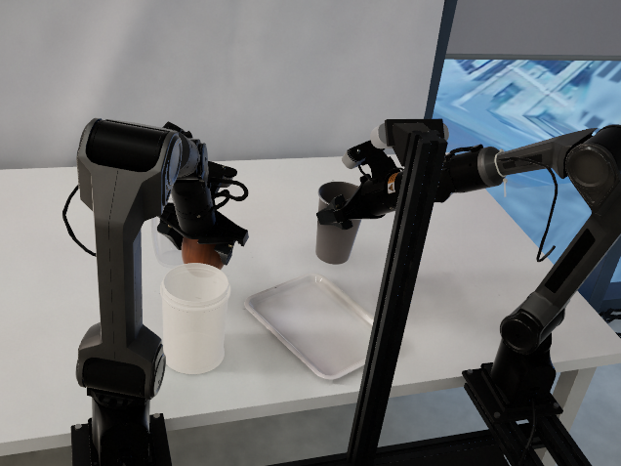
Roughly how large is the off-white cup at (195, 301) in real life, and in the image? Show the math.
True size ≈ 16.9 cm
Opposite edges: (195, 263), (195, 374)
Size in the image = 374 - 263 = 111 px
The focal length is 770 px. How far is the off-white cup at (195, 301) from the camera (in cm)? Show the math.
Distance from the camera = focal length · true size / size in the image = 770 · 16.9 / 111 = 117.2 cm
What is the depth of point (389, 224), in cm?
161.1
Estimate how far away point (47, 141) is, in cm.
164.9
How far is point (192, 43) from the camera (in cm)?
162.7
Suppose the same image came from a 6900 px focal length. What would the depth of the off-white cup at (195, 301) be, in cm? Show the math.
Distance from the camera = focal length · true size / size in the image = 6900 · 16.9 / 111 = 1050.5 cm
